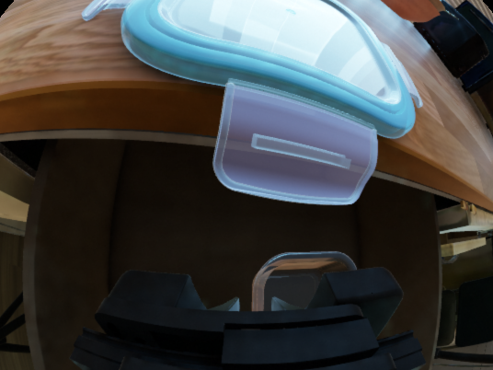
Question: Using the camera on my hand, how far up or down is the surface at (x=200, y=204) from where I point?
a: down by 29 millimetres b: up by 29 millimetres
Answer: b

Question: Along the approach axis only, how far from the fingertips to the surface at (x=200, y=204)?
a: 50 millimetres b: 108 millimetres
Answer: b

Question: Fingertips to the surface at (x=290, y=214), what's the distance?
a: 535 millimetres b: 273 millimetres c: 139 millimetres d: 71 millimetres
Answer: c

